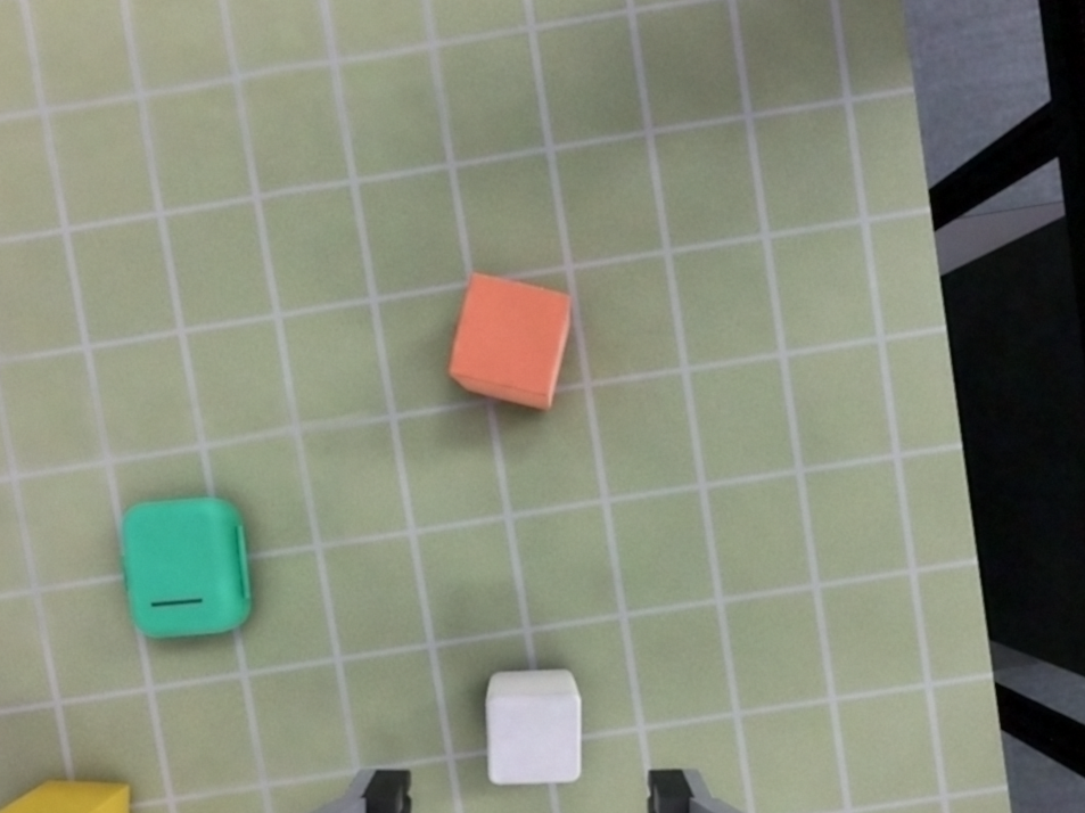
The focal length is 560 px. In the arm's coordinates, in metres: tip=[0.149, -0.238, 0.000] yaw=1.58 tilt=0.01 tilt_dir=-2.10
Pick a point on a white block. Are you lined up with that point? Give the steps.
White block: pixel (543, 722)
Going straight down, the gripper lands at: (532, 743)
Offset right in the image ≈ 0.004 m
Offset up in the image ≈ 0.007 m
Image right, in the arm's axes = (cos(yaw), sin(yaw)) = (cos(1.58), sin(1.58)) = (-0.009, 1.000)
Image up, in the arm's axes = (-sin(yaw), cos(yaw)) = (-1.000, -0.009)
Move = offset right × image right + offset up × image up = 0.004 × (-0.009, 1.000) + 0.007 × (-1.000, -0.009) = (-0.007, 0.004) m
Target = tip + move = (0.149, -0.238) + (-0.007, 0.004) = (0.142, -0.234) m
Length of the move = √((-0.007)² + 0.004²) = 0.008 m
Lined up (within 0.02 m)? 0.008 < 0.02, so yes
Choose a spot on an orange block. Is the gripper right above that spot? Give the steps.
Orange block: pixel (522, 354)
Going straight down, the gripper lands at: (532, 743)
Offset right in the image ≈ -0.004 m
Offset up in the image ≈ 0.135 m
Image right, in the arm's axes = (cos(yaw), sin(yaw)) = (cos(1.58), sin(1.58)) = (-0.009, 1.000)
Image up, in the arm's axes = (-sin(yaw), cos(yaw)) = (-1.000, -0.009)
Move = offset right × image right + offset up × image up = -0.004 × (-0.009, 1.000) + 0.135 × (-1.000, -0.009) = (-0.135, -0.005) m
Target = tip + move = (0.149, -0.238) + (-0.135, -0.005) = (0.014, -0.243) m
Length of the move = √((-0.135)² + (-0.005)²) = 0.135 m
Lined up (within 0.02 m)? 0.135 ≥ 0.02, so no
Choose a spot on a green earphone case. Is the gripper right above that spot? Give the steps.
Green earphone case: pixel (187, 574)
Going straight down, the gripper lands at: (532, 743)
Offset right in the image ≈ -0.128 m
Offset up in the image ≈ 0.057 m
Image right, in the arm's axes = (cos(yaw), sin(yaw)) = (cos(1.58), sin(1.58)) = (-0.009, 1.000)
Image up, in the arm's axes = (-sin(yaw), cos(yaw)) = (-1.000, -0.009)
Move = offset right × image right + offset up × image up = -0.128 × (-0.009, 1.000) + 0.057 × (-1.000, -0.009) = (-0.056, -0.129) m
Target = tip + move = (0.149, -0.238) + (-0.056, -0.129) = (0.093, -0.367) m
Length of the move = √((-0.056)² + (-0.129)²) = 0.141 m
Lined up (within 0.02 m)? 0.141 ≥ 0.02, so no
